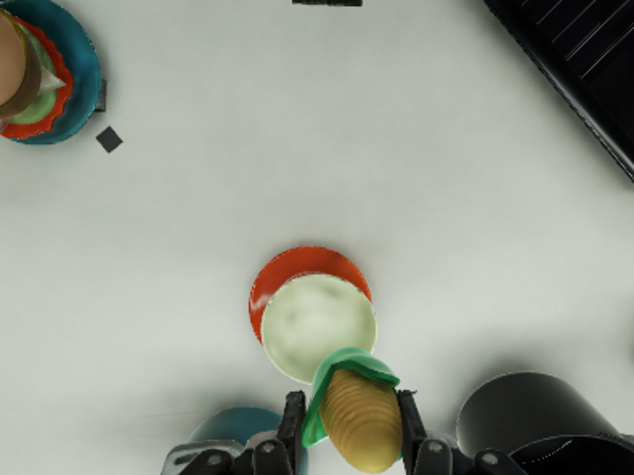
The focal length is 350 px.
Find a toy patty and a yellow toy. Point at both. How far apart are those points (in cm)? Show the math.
Toy patty: at (29, 89), depth: about 22.3 cm
Yellow toy: at (360, 416), depth: about 15.2 cm
Offset in the image plane: about 27.0 cm
Depth offset = 22.3 - 15.2 = 7.1 cm
Straight-line distance = sqrt(offset in the image plane^2 + depth offset^2) = sqrt(27.0^2 + 7.1^2) = 27.9 cm
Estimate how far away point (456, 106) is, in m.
0.268
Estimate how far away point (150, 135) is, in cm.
26.6
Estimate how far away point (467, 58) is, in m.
0.262
